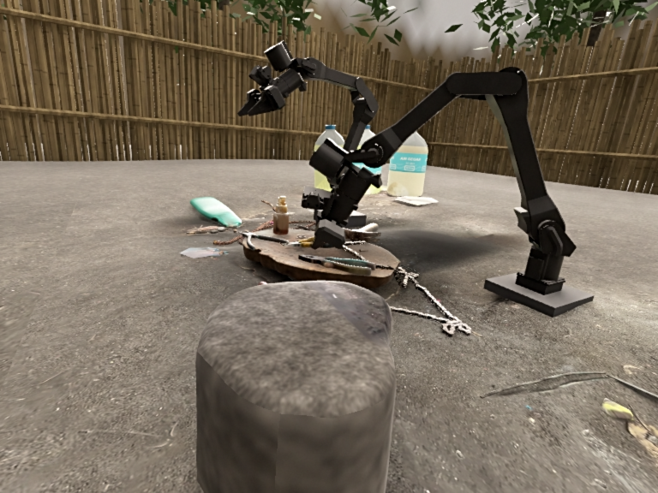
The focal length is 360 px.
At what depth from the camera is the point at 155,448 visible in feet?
1.219

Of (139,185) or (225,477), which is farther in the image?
(139,185)

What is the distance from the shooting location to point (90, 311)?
0.626 metres

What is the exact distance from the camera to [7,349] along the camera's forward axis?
52.5 centimetres

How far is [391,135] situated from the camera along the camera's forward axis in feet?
2.231

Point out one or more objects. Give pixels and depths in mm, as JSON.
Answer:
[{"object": "dark stump", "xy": [272, 429], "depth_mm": 241}, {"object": "plastic scrap", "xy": [208, 252], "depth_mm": 894}, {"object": "teal handled pliers", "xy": [353, 269], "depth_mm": 695}, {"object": "brownish bottle", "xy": [278, 218], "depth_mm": 918}, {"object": "silver bicycle chain", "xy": [409, 276], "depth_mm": 822}]

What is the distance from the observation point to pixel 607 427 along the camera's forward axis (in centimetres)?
41.9

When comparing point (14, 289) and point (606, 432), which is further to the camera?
point (14, 289)

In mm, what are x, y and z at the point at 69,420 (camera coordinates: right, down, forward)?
(-290, 195, 401)

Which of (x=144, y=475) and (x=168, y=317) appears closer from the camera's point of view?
(x=144, y=475)

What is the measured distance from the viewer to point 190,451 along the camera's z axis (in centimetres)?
37.0

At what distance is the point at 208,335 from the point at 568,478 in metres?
0.365

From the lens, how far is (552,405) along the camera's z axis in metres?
0.439

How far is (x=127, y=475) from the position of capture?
13.45 inches

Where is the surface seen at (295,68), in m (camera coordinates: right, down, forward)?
(-0.105, -0.556, 1.115)

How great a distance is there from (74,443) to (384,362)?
33.9 centimetres

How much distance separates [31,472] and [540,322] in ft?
2.302

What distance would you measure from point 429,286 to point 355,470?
0.565m
